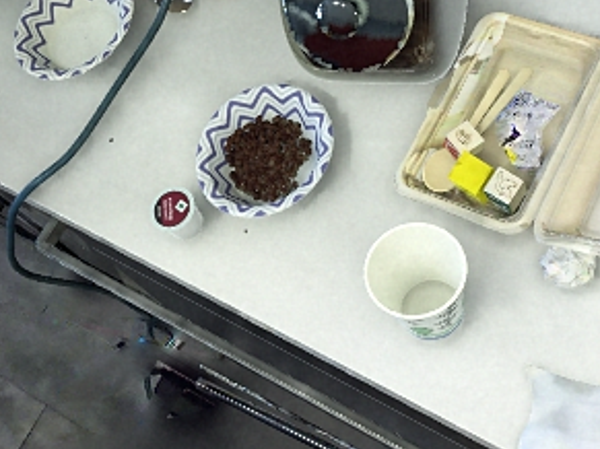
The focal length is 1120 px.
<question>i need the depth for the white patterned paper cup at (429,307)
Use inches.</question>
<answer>roughly 41.9 inches</answer>
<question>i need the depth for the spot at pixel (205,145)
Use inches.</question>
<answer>roughly 46.2 inches</answer>
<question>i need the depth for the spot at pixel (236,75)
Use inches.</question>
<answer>roughly 48.7 inches</answer>
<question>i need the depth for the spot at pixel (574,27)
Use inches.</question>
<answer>roughly 45.0 inches</answer>
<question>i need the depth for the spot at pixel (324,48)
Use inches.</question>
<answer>roughly 41.9 inches</answer>
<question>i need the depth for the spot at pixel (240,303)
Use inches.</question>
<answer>roughly 44.5 inches</answer>
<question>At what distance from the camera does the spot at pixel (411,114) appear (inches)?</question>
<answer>roughly 45.5 inches</answer>
